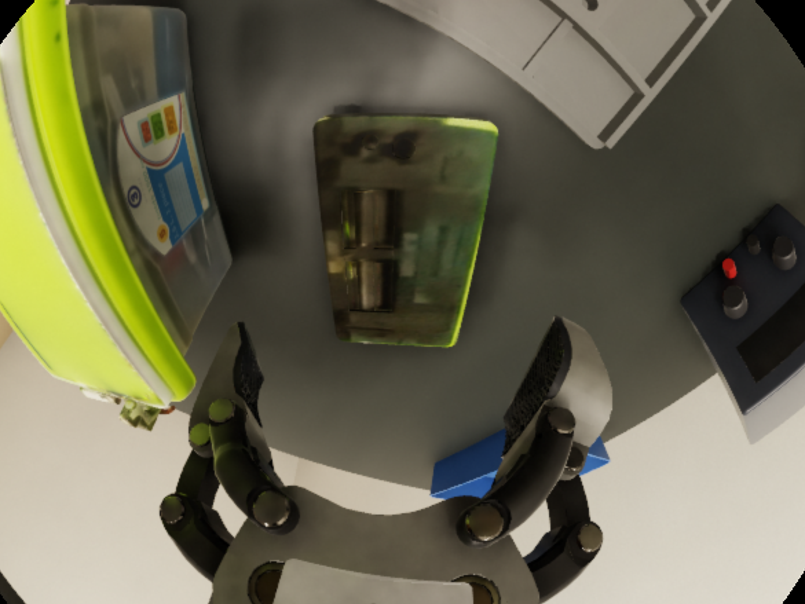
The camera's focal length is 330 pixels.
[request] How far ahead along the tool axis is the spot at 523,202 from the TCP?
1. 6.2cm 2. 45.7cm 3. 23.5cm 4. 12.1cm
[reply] 1.
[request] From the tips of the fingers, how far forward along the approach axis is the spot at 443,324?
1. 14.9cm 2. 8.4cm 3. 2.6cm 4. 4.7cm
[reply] 4.
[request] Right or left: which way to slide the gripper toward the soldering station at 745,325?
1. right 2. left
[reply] 1.
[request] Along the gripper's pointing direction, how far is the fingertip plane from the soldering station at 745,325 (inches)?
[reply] 0.2in
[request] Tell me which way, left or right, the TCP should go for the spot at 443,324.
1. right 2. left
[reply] 1.
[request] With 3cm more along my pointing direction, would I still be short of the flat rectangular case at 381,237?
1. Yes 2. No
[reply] 1.
